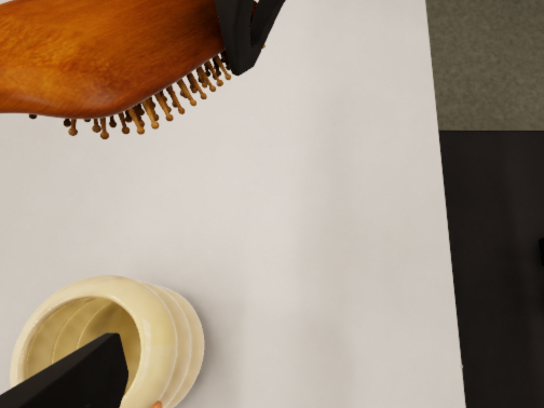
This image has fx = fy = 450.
Are my finger tips less than 10 centimeters off from the point at (x=313, y=392)? Return a boolean.
false

Looking at this photo, what's the depth of the point at (x=239, y=264)?
40.2 centimeters or so.

On which side, left or right, of the fingers is the point at (x=239, y=264)?
Left, I think.

